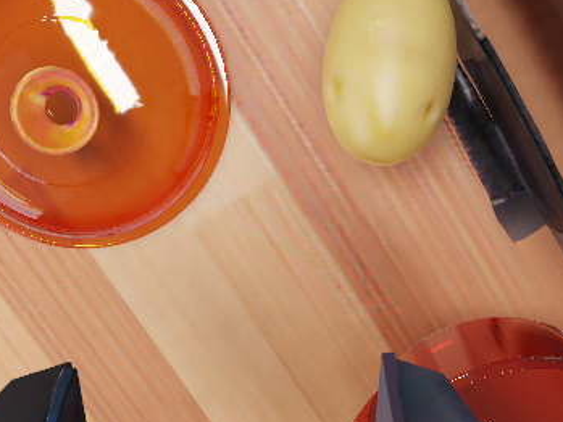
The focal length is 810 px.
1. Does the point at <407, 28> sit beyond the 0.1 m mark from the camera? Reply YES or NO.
YES
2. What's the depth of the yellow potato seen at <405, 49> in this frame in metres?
0.188
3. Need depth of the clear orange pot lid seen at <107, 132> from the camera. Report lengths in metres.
0.210
